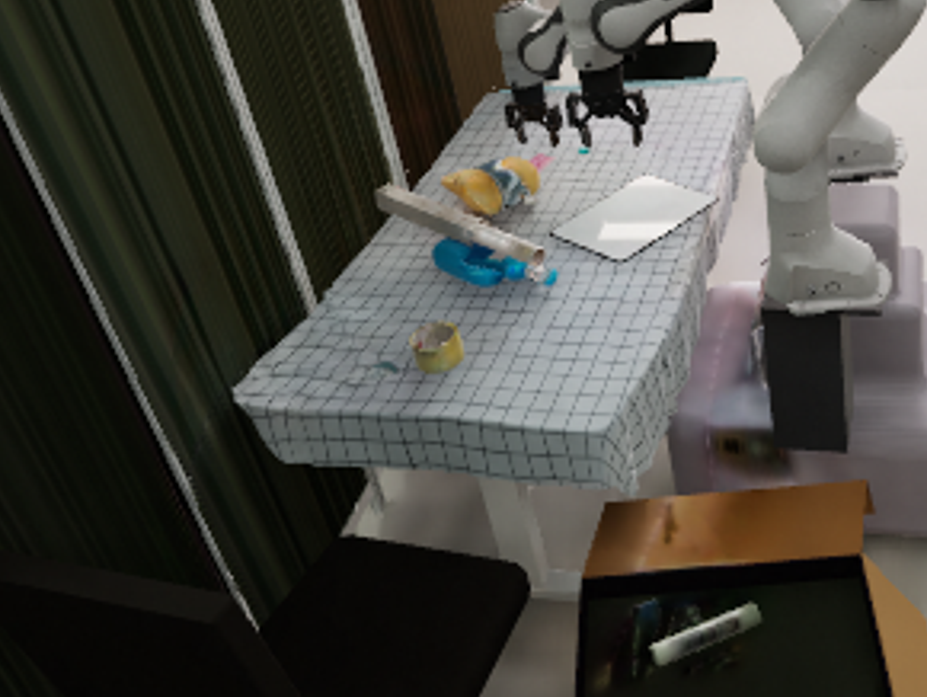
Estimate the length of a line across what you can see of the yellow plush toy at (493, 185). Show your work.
Actual span ≈ 19.1 cm
Opposite edges: (457, 195), (540, 174)
Span in pixels = √((540 − 457)² + (195 − 174)²) = 86 px
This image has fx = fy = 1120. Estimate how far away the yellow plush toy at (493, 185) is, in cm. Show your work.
Depth = focal length × actual span / span in pixels = 1120 × 19.1 / 86 = 248.7 cm
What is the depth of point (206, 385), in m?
2.03
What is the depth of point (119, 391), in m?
1.77
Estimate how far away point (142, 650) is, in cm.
127.4
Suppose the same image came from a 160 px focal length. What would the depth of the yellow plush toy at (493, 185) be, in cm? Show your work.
Depth = focal length × actual span / span in pixels = 160 × 19.1 / 86 = 35.5 cm
